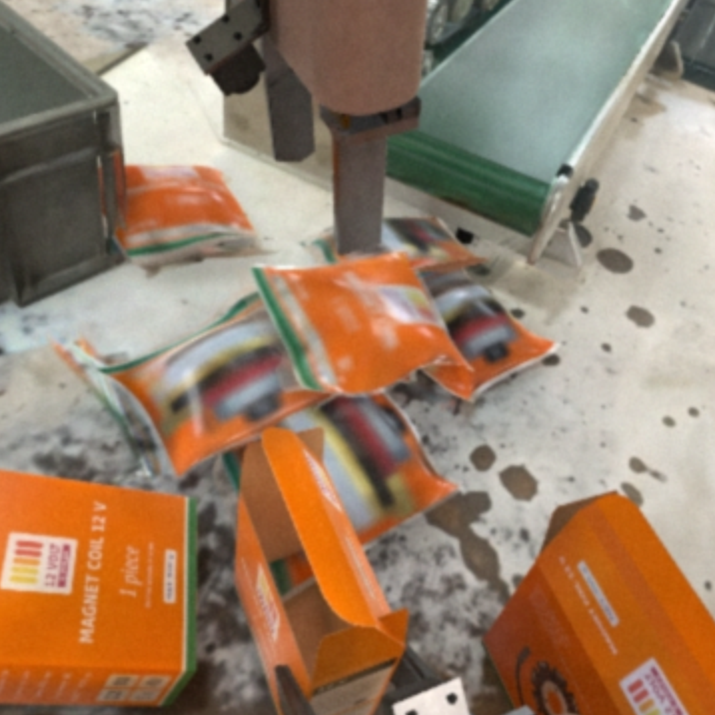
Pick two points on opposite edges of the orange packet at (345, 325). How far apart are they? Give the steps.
True size ≈ 13.4 cm
Endpoints: (260, 334), (440, 316)
Size in the image = √((440 − 260)² + (334 − 316)²) = 181 px
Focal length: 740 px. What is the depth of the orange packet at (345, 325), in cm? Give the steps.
Depth = focal length × true size ÷ size in the image = 740 × 13.4 ÷ 181 = 54.8 cm
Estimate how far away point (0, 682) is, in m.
0.34
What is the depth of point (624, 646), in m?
0.33
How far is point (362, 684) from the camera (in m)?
0.35
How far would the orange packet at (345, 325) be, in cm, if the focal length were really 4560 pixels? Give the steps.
Depth = focal length × true size ÷ size in the image = 4560 × 13.4 ÷ 181 = 337.6 cm
